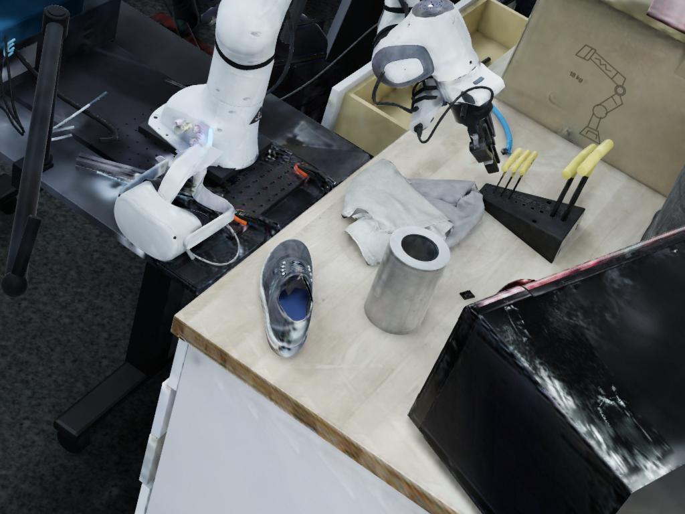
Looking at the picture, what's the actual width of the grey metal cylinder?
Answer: ~0.10 metres.
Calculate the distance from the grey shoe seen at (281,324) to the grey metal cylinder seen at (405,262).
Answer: ~0.22 metres.
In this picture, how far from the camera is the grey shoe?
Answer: ~1.77 metres.
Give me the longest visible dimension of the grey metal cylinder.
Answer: ~0.18 metres.
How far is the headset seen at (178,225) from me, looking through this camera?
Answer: ~2.01 metres.
